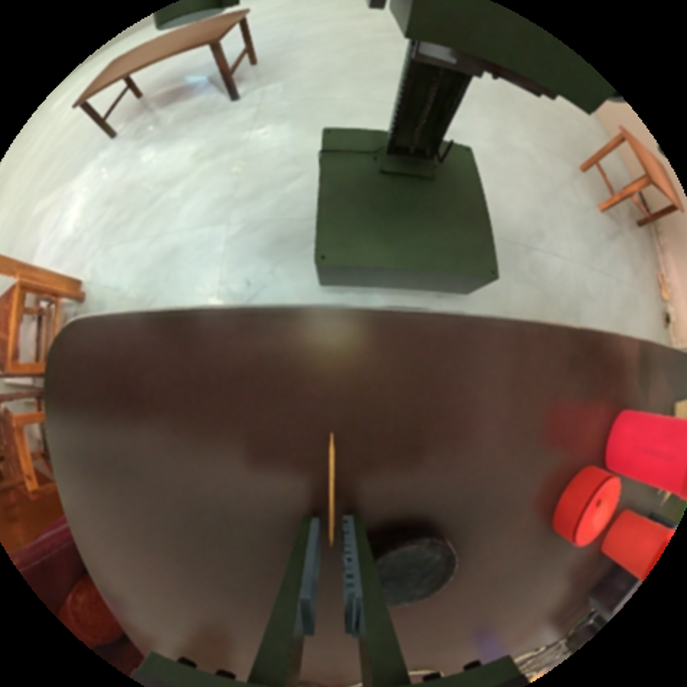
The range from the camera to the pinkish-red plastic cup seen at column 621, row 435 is 9.8 centimetres.
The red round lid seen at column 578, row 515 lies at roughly 8.6 centimetres from the camera.
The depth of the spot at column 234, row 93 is 88.4 centimetres.
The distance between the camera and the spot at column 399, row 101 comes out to 41.9 centimetres.
